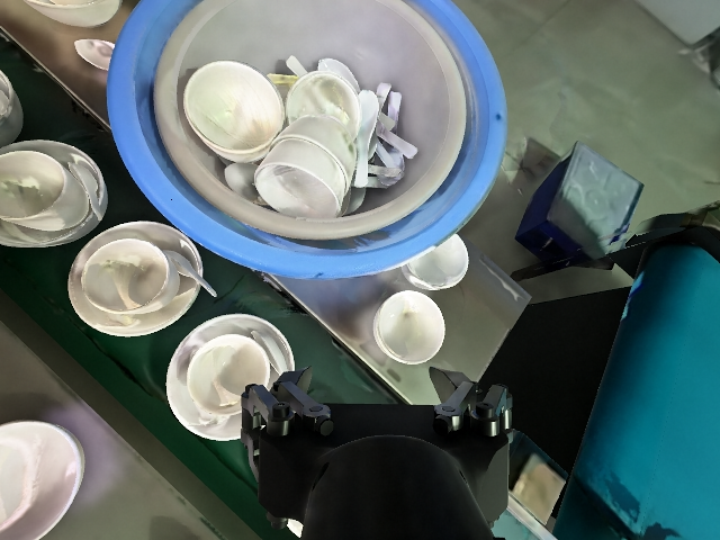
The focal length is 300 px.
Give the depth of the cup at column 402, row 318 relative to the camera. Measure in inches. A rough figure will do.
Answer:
It's 13 inches away.
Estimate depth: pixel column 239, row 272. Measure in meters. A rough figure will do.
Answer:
Pixel column 239, row 272 sits about 0.36 meters away.
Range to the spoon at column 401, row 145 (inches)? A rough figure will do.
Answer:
13 inches.
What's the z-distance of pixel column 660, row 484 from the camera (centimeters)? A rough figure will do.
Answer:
43 centimeters or so.
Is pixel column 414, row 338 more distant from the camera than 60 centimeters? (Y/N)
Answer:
N
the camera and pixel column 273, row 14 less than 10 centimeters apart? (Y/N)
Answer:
N
